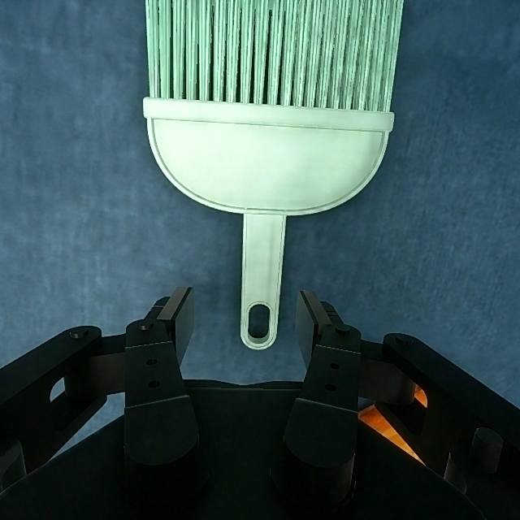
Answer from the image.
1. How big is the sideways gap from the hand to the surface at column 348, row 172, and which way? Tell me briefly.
Around 0.052 m right.
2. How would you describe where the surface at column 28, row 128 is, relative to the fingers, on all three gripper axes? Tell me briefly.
0.106 m left, 0.081 m up and 0.040 m forward, relative to the hand.
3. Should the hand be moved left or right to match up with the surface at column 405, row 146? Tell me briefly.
Should be right.
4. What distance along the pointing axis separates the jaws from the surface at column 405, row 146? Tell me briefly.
0.042 m along the approach axis.
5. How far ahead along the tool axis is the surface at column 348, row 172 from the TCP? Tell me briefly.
Looks like 0.033 m.
